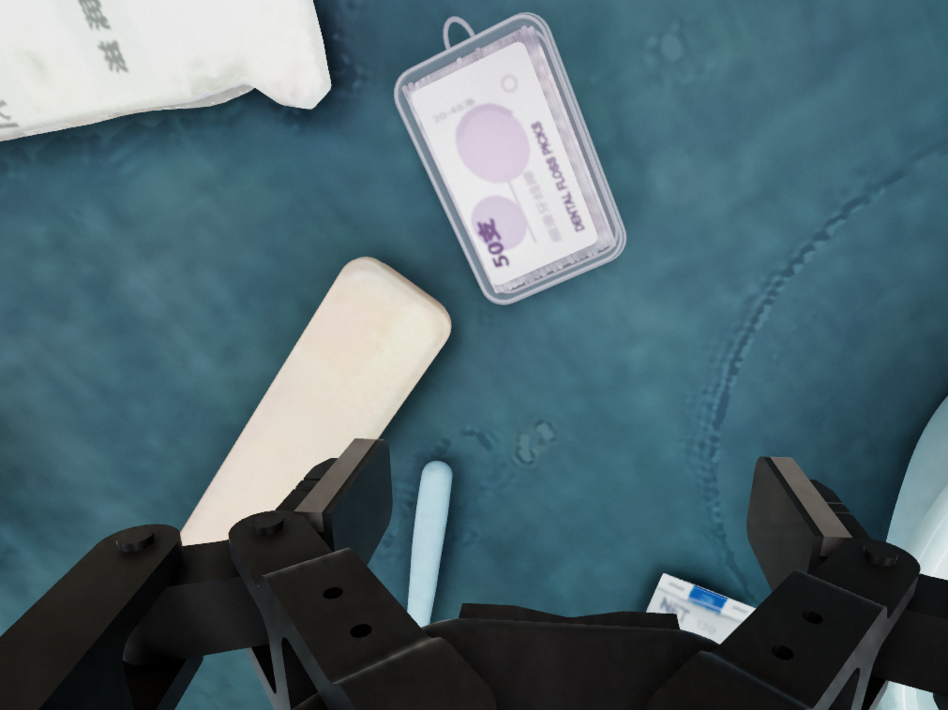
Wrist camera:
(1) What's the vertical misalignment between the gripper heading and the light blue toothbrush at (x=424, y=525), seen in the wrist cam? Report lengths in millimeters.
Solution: down: 97
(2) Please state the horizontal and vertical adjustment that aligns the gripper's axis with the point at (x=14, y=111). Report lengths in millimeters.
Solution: left: 215, up: 90
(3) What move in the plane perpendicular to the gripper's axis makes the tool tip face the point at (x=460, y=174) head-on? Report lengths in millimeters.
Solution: left: 44, up: 68
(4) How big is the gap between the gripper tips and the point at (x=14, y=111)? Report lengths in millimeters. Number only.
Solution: 263
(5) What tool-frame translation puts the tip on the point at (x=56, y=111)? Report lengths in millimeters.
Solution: left: 198, up: 90, forward: 121
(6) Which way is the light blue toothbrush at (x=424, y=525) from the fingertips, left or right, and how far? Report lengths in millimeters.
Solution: left: 73
